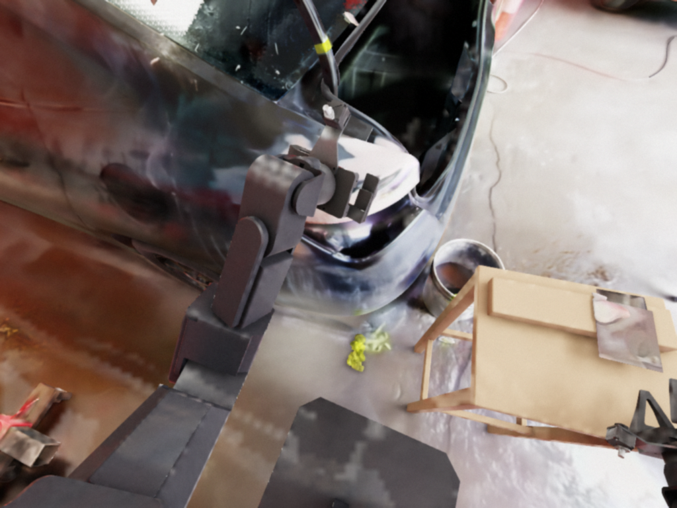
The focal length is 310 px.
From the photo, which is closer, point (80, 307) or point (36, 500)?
point (36, 500)

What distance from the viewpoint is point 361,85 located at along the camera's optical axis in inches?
64.18

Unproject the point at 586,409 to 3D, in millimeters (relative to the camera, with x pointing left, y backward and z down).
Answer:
(-456, -566, 285)

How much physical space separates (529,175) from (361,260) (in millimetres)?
1712

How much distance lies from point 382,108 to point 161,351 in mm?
1637

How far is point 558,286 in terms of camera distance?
67.8 centimetres

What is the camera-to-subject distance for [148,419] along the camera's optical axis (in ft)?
0.891

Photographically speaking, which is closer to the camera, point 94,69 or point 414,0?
point 94,69

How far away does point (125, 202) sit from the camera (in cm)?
83.2

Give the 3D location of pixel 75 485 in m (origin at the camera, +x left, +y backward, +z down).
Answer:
(0.158, -0.185, 0.139)

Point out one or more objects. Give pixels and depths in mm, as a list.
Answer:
- pinkish-white blob (609, 310): 609 mm
- thin grey sheet (634, 349): 578 mm

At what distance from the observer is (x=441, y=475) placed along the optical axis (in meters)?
1.047

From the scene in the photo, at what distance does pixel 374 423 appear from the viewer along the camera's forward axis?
113.1 cm

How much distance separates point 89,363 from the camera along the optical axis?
1.519 m

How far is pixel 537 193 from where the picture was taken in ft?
6.136

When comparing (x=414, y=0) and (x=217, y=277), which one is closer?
(x=217, y=277)

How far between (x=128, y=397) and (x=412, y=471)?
4.239 feet

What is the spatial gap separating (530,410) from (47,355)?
6.808 ft
